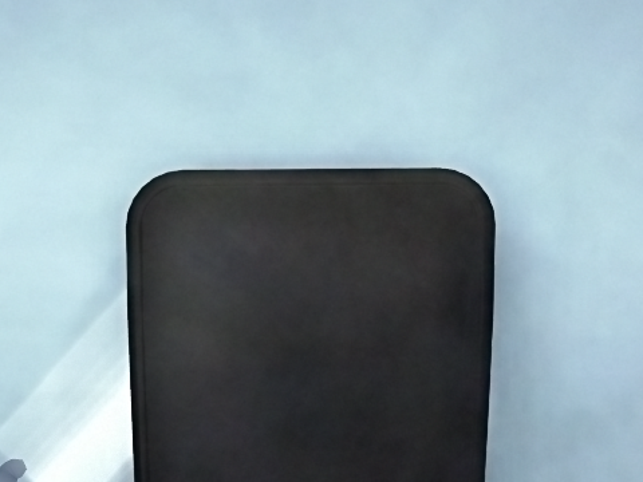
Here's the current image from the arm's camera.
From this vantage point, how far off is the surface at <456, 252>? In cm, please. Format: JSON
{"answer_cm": 13.2}
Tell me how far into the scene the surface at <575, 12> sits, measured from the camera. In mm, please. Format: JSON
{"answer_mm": 168}
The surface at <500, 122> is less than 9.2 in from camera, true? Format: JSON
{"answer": true}
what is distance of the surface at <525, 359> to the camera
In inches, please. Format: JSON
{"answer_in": 6.5}
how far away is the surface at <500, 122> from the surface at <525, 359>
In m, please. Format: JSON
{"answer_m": 0.041}
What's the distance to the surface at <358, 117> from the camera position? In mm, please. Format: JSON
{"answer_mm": 165}
